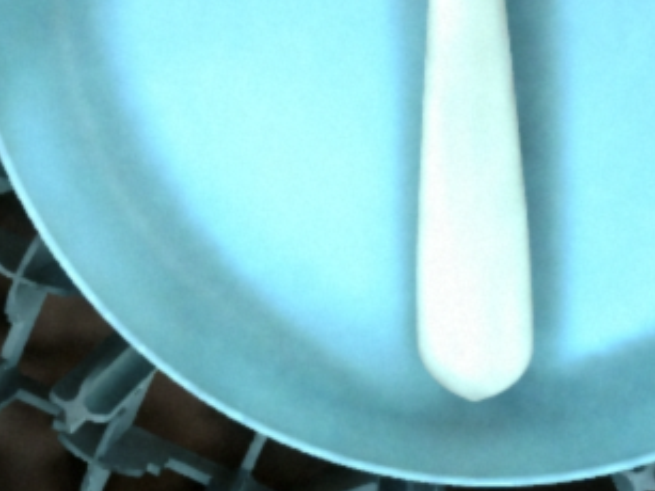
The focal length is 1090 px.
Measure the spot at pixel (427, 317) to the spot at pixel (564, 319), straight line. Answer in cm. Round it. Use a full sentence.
The actual distance between the spot at pixel (427, 317) and the spot at pixel (564, 319) is close to 3 cm.
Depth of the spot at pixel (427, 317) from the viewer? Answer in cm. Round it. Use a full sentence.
The estimated depth of the spot at pixel (427, 317) from the camera is 21 cm.
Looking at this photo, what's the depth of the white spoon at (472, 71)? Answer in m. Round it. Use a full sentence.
Along the camera's viewing axis, the white spoon at (472, 71) is 0.19 m out.
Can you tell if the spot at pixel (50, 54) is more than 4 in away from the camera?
Yes
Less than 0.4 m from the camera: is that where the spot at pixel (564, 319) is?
Yes
